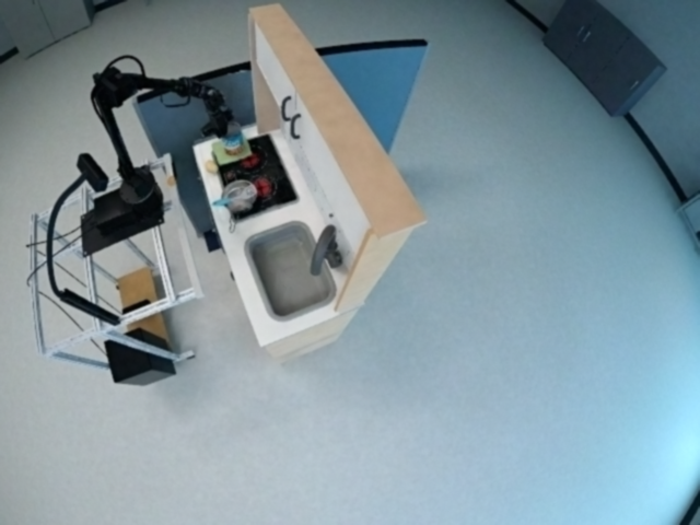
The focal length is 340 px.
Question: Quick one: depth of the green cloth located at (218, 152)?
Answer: Approx. 0.92 meters

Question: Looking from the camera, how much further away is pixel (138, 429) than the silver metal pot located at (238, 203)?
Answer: Approx. 0.28 meters

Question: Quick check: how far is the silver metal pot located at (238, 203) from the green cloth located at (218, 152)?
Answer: Approx. 0.20 meters

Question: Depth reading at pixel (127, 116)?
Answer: Approx. 1.76 meters

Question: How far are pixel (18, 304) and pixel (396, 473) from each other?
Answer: Approx. 2.18 meters

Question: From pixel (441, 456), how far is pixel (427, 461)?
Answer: Approx. 0.07 meters

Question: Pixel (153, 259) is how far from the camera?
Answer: Approx. 1.46 meters

